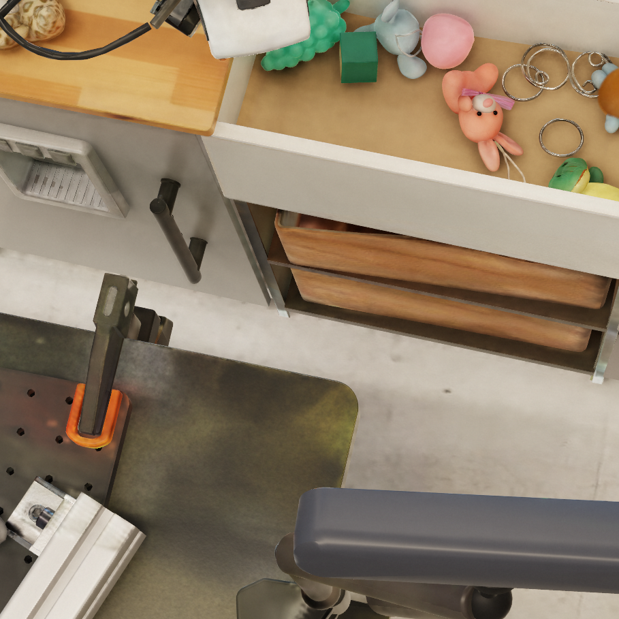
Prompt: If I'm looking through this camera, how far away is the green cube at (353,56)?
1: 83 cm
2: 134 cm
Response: 2

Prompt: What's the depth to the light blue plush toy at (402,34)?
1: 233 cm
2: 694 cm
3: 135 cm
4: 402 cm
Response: 3

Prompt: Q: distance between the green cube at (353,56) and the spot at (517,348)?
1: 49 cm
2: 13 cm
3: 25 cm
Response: 1

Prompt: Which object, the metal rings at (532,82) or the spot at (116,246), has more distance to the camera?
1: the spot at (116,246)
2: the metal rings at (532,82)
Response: 1

